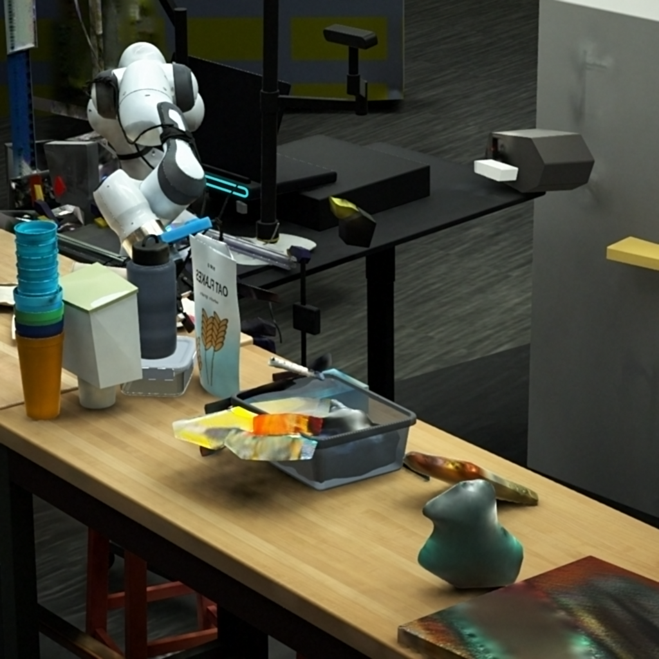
1. Please tell me whether point column 445, row 656 or the blue cup at column 24, row 275 is farther from the camera.
the blue cup at column 24, row 275
2. Please tell me whether point column 279, row 187 or the tall orange cup at column 46, row 374 is farther from the camera.
point column 279, row 187
3. Please tell me whether point column 81, row 343 or point column 551, row 613 is farther from the camera.
point column 81, row 343
